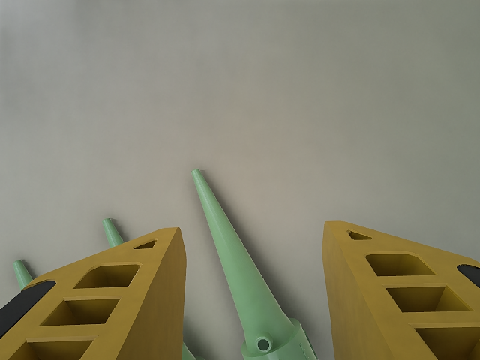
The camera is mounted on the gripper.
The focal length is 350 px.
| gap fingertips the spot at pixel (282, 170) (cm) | 6.4 |
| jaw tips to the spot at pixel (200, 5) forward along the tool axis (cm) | 9.4 |
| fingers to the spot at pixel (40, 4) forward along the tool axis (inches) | 4.0 |
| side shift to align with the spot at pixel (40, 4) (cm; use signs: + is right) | -9.4 |
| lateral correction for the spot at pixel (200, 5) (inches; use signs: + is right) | -0.8 |
